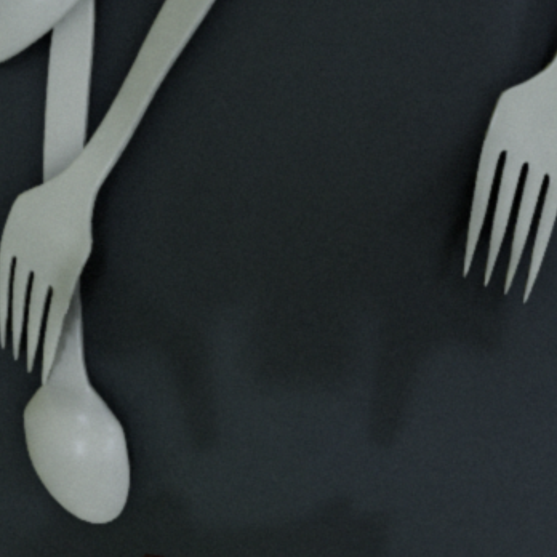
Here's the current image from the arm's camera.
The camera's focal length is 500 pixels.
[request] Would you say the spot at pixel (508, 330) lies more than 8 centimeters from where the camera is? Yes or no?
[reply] Yes
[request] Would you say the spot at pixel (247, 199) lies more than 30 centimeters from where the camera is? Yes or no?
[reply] No
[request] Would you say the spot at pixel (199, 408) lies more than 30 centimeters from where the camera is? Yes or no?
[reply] No
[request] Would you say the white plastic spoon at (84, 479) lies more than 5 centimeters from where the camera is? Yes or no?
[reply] Yes
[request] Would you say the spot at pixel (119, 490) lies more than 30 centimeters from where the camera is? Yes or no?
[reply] No
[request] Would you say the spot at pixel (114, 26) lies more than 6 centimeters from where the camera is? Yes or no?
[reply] Yes
